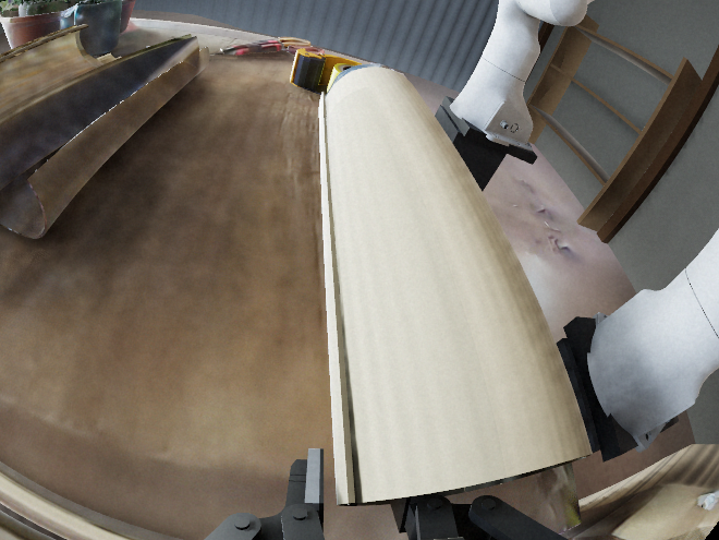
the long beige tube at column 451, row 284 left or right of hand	right
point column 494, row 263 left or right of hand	right
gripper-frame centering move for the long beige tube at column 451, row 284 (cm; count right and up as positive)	3.7, 8.2
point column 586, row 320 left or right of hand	right
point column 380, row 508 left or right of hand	right
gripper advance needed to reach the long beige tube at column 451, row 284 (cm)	0.8
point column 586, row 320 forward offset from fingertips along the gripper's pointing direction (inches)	7.2
